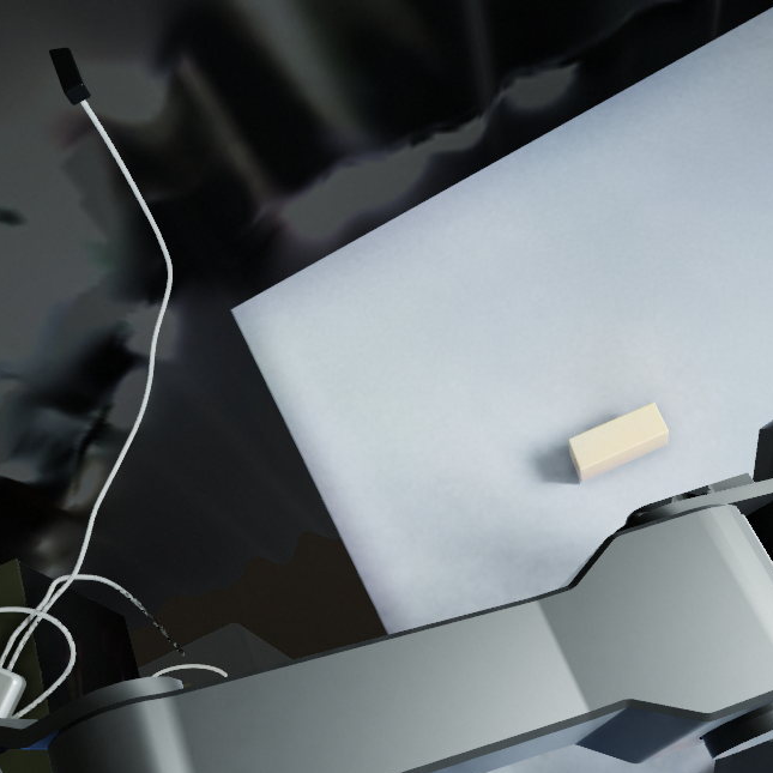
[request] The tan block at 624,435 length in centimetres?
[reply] 6.0 centimetres.
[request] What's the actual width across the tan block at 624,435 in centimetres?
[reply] 2.9 centimetres.
